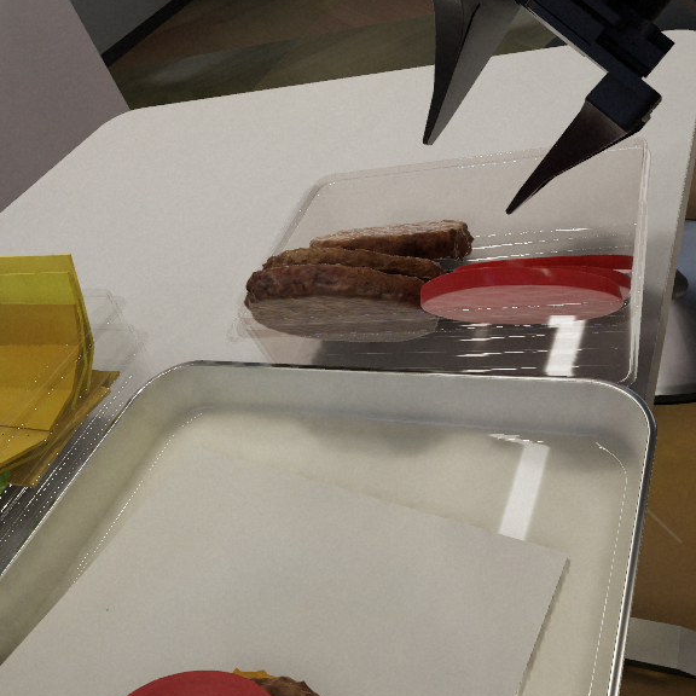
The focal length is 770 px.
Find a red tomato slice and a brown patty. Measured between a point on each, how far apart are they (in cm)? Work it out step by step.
Red tomato slice: at (494, 282), depth ≈ 29.4 cm
Brown patty: at (260, 300), depth ≈ 34.5 cm
Difference across the image ≈ 9.7 cm
Depth difference = 34.5 − 29.4 = 5.1 cm
Total distance = √(difference across the image² + depth difference²) = √(9.7² + 5.1²) = 11.0 cm
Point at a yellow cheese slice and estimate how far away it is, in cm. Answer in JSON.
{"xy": [28, 294], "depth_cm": 40.5}
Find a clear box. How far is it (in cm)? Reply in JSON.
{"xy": [108, 388], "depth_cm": 37.4}
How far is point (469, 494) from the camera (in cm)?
32.2
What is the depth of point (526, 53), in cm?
64.1
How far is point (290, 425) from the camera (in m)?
0.39
